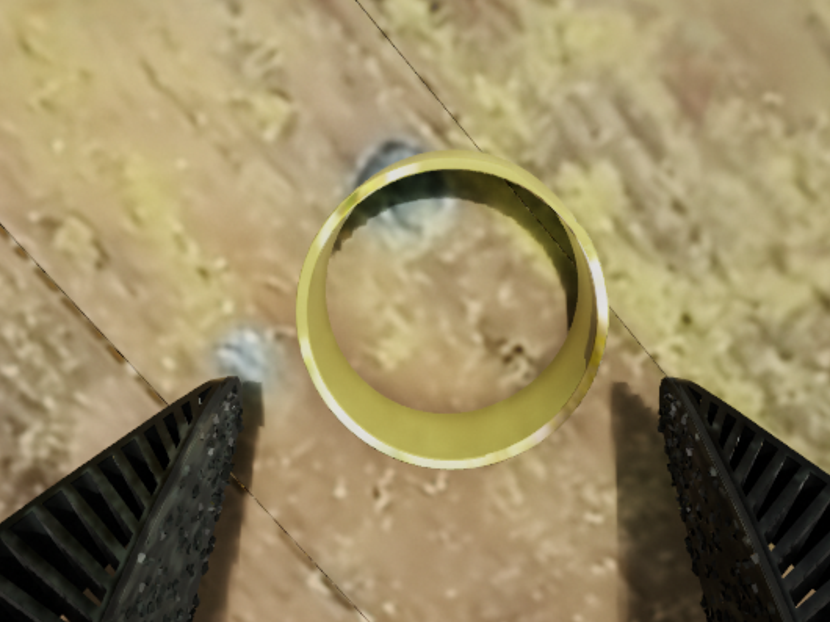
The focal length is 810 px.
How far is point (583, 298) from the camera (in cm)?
14.4
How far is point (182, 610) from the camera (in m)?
0.110
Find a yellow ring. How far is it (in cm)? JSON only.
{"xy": [537, 401], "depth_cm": 14.3}
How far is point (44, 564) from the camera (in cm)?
9.5
